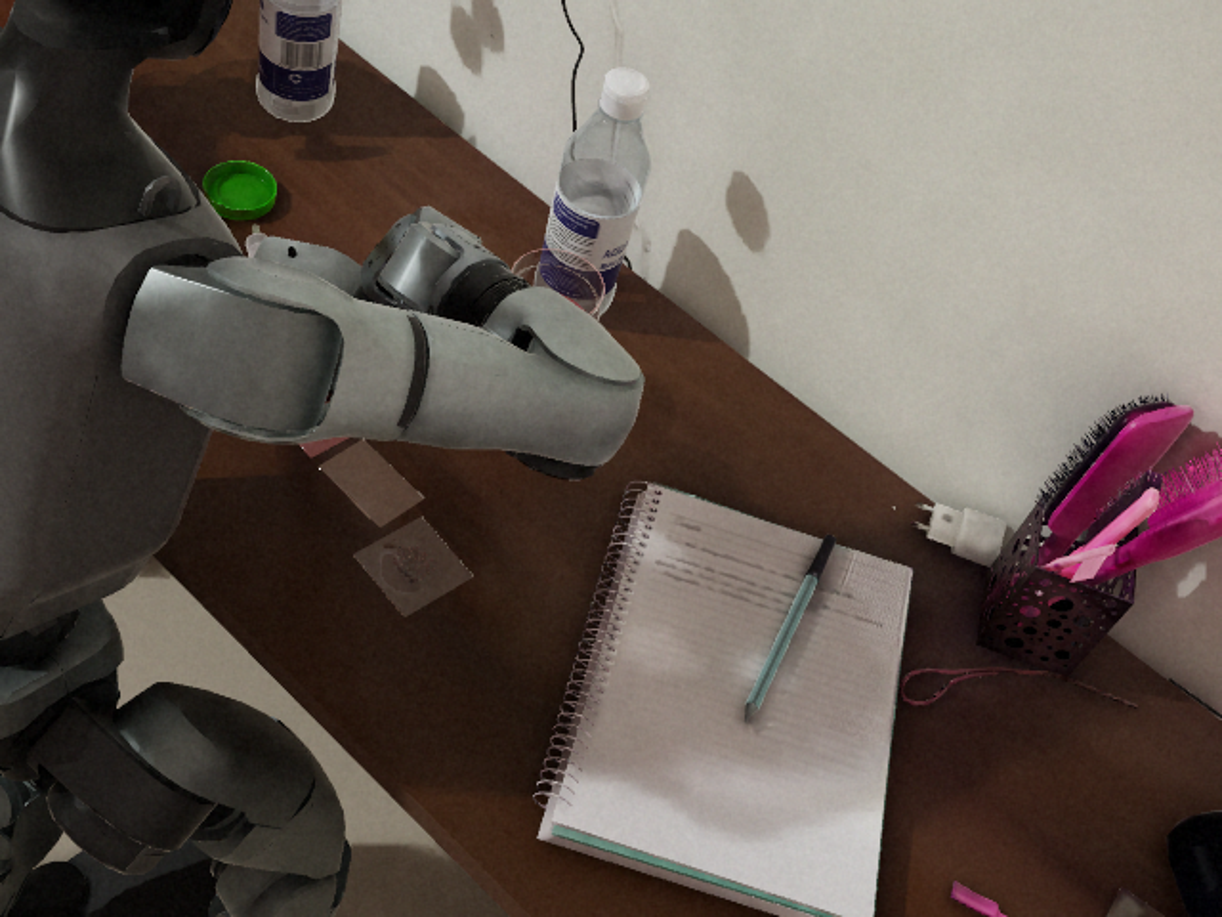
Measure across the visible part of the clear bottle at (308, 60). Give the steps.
Real size ≈ 6.2 cm
Endpoints: (259, 58), (336, 62)
Apparent size = sqrt((336 - 259)^2 + (62 - 58)^2) = 77 px
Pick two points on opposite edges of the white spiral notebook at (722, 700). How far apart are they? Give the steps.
Real size ≈ 21.6 cm
Endpoints: (578, 657), (891, 751)
Apparent size = sqrt((891 - 578)^2 + (751 - 657)^2) = 327 px
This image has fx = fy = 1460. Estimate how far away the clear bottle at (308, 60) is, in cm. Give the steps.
Distance = focal length * real size / apparent size = 1460 * 6.2 / 77 = 117.6 cm
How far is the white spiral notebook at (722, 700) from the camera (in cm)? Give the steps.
Distance = focal length * real size / apparent size = 1460 * 21.6 / 327 = 96.4 cm
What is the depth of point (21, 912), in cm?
148.8
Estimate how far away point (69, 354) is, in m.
0.683
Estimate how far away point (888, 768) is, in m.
0.960
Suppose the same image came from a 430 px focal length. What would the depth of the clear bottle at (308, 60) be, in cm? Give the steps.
Distance = focal length * real size / apparent size = 430 * 6.2 / 77 = 34.6 cm
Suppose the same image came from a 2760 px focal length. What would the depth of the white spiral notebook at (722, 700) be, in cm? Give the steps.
Distance = focal length * real size / apparent size = 2760 * 21.6 / 327 = 182.3 cm
